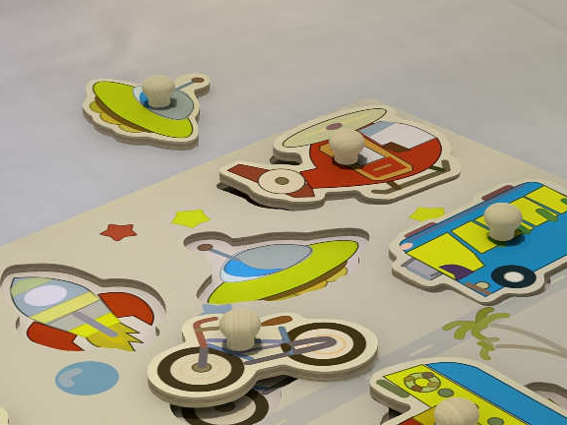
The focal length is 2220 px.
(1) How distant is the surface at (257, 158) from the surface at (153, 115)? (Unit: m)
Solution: 0.058 m
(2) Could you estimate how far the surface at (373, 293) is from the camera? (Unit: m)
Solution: 0.701 m
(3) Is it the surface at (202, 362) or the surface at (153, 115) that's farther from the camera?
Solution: the surface at (153, 115)
